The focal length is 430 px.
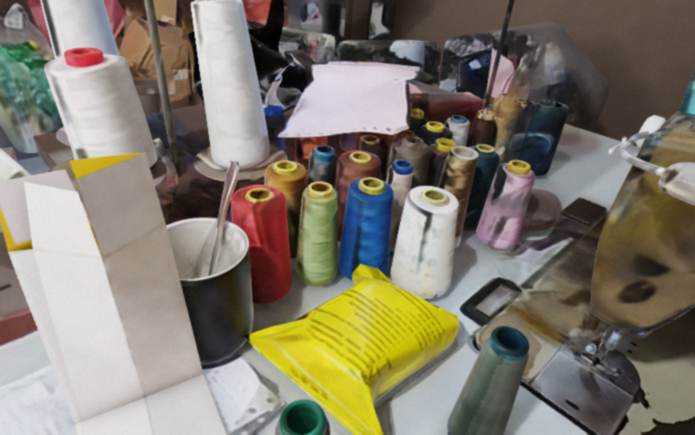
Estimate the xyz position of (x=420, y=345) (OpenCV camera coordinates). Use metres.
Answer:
(0.058, 0.102, 0.346)

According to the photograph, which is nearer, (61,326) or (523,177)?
(61,326)

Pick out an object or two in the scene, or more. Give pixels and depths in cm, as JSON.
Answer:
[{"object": "yellow packet", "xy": [339, 361], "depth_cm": 31.6}, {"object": "white thread cone", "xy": [91, 74], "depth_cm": 36.3}, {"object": "grey-green thread cone", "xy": [482, 411], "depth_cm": 28.1}, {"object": "light green thread cone", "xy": [316, 265], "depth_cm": 42.9}, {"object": "lilac sheet", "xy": [364, 83], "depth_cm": 56.6}]

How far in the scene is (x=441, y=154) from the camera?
0.506 metres

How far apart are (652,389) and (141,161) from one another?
436 millimetres

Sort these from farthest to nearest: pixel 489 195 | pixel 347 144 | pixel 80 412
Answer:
pixel 347 144
pixel 489 195
pixel 80 412

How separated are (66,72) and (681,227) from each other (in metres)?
0.471

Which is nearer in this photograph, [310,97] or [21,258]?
[21,258]

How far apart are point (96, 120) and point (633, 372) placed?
523 mm

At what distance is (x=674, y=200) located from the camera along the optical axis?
0.276 metres

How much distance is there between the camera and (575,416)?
343mm

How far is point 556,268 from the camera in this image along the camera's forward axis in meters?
0.502

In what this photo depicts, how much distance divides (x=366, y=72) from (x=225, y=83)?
23.7cm

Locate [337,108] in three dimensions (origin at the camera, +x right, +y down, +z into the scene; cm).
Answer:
(-1.3, -13.2, 52.4)

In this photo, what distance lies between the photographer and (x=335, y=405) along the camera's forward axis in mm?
318

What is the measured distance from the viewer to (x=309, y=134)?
1.604 ft

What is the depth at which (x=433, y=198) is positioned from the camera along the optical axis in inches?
16.49

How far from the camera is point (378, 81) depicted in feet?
1.856
